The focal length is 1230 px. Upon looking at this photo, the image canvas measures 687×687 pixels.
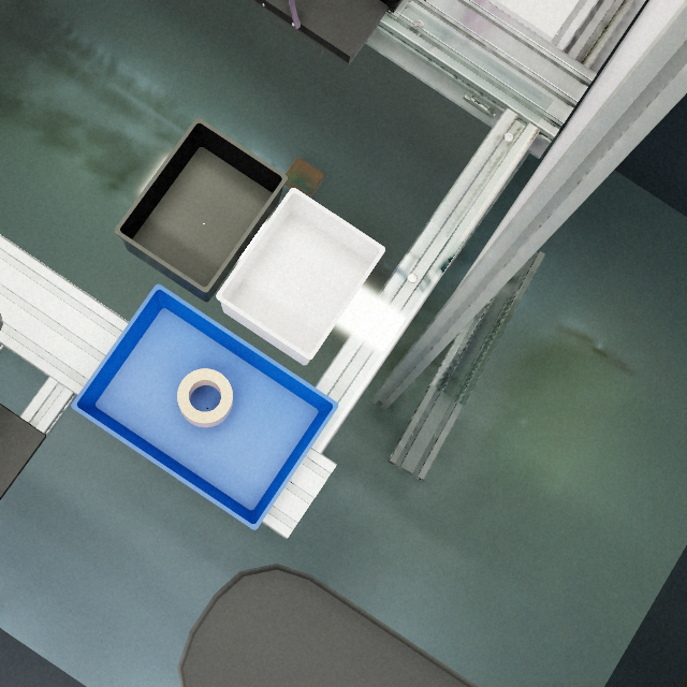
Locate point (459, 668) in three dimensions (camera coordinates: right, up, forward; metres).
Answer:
(0.186, -0.518, 1.957)

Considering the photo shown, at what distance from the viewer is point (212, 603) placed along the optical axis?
1196 mm

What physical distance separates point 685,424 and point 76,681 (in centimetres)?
107.3

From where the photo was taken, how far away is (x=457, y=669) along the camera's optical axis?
195.7 centimetres

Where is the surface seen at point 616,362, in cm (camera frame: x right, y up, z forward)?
(46.1, -3.2, 207.2)

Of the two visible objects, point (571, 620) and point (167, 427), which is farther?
point (571, 620)

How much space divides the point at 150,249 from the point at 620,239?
1087 millimetres

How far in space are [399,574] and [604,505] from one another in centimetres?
36.0

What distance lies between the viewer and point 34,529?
1940mm

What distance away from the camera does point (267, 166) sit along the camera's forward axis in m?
1.218

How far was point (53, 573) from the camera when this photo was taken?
6.332 feet

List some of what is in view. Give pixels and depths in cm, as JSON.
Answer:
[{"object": "dark grey bin", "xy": [191, 257], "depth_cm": 126.8}, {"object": "white bin", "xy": [297, 224], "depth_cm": 128.3}, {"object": "blue tray", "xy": [264, 437], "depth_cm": 124.1}]

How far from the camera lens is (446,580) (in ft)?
6.499

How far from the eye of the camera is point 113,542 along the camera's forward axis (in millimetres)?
1947

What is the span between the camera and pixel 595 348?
2.073 m

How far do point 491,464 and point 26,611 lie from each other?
0.777 m

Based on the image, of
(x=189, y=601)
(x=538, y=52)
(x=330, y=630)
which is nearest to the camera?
(x=330, y=630)

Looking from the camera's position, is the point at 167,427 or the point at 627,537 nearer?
the point at 167,427
